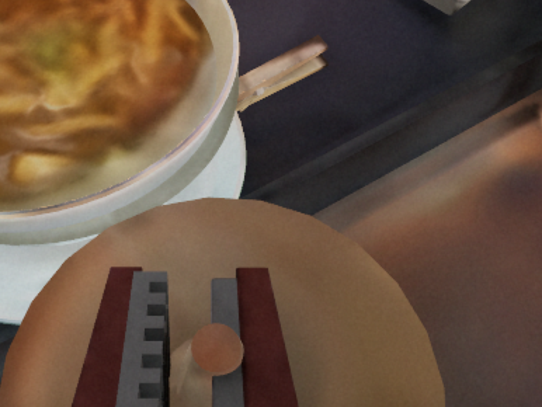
Q: Depth to the spot at (172, 375), please.
A: Approx. 0.093 metres
Q: The spot at (218, 267) closer than the spot at (52, 10)? True or false?
A: True
Q: Checking: how far is the spot at (3, 72) from my camera right now?
A: Approx. 0.338 metres
Q: which is nearer, the spot at (89, 55) or the spot at (281, 406)
A: The spot at (281, 406)
Q: what is distance of the spot at (82, 14) to the camera
A: Approx. 0.364 metres
